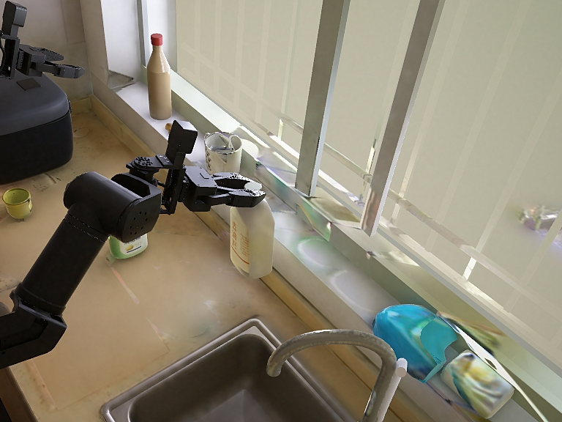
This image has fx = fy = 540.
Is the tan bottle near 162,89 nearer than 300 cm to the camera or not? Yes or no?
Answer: yes
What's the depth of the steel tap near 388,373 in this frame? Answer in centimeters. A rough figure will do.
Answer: 82 cm
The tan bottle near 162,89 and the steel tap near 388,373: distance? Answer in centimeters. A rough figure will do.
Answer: 103 cm
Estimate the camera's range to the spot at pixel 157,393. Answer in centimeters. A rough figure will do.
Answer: 110 cm
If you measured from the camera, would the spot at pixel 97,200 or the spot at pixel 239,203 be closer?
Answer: the spot at pixel 97,200
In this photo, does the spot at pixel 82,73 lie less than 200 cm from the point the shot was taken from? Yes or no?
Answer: yes
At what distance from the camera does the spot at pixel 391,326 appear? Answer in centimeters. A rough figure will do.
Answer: 102 cm
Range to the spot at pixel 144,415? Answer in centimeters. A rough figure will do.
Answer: 111 cm
